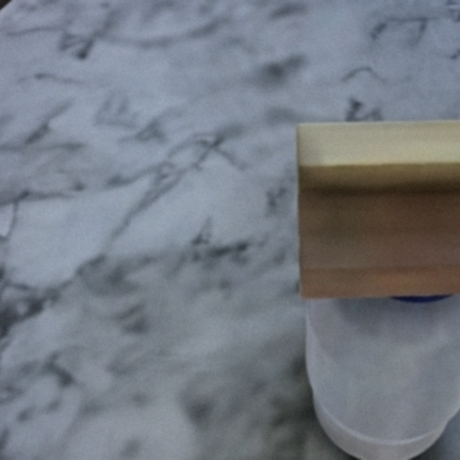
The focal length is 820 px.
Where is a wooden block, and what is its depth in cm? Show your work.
Location: (372, 157)
Opposite edges: (445, 120), (447, 188)
Span in pixels = √((447 - 445)² + (188 - 120)²) = 68 px
Real span ≈ 1.8 cm
Distance from the camera = focal length · real span / span in pixels = 820 · 1.8 / 68 = 21.7 cm
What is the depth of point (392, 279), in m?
0.20
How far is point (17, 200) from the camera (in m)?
0.39
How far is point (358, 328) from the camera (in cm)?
23.8
